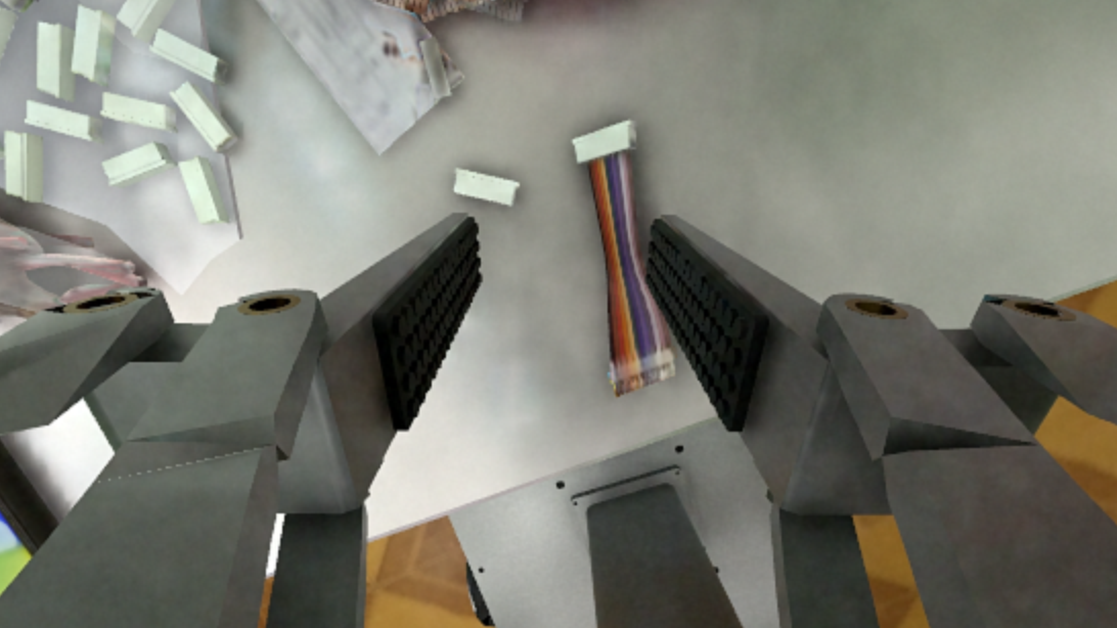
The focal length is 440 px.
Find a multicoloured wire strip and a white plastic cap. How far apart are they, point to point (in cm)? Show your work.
Multicoloured wire strip: pixel (631, 293), depth ~ 16.0 cm
White plastic cap: pixel (502, 195), depth ~ 15.3 cm
Difference across the image ~ 5.7 cm
Depth difference = 16.0 - 15.3 = 0.7 cm
Straight-line distance = sqrt(difference across the image**2 + depth difference**2) = sqrt(5.7**2 + 0.7**2) = 5.7 cm
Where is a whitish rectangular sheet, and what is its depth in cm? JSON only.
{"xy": [387, 84], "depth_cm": 14.9}
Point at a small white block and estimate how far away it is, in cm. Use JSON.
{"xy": [37, 113], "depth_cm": 14.8}
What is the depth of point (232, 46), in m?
0.148
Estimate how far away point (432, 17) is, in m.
0.141
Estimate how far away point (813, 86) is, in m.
0.151
